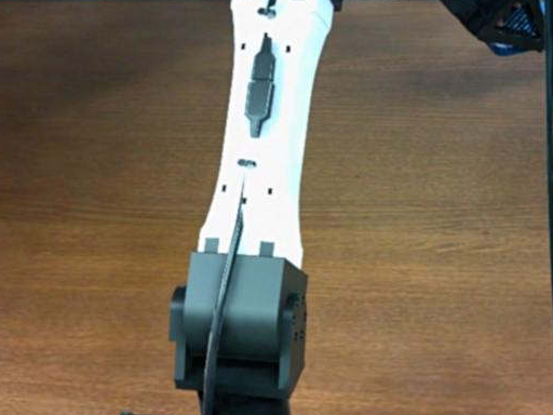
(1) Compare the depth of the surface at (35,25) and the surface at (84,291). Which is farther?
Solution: the surface at (35,25)
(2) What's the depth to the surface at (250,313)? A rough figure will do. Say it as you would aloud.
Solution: five feet
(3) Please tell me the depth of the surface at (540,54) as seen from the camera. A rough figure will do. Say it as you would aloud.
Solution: seven feet
